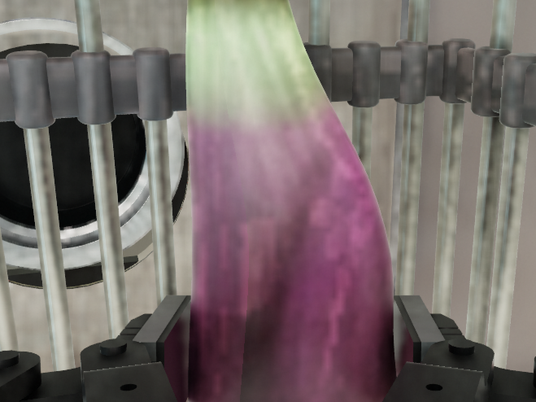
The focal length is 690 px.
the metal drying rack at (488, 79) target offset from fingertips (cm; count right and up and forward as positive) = (4.8, 6.4, 0.6)
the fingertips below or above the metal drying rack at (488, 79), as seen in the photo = below
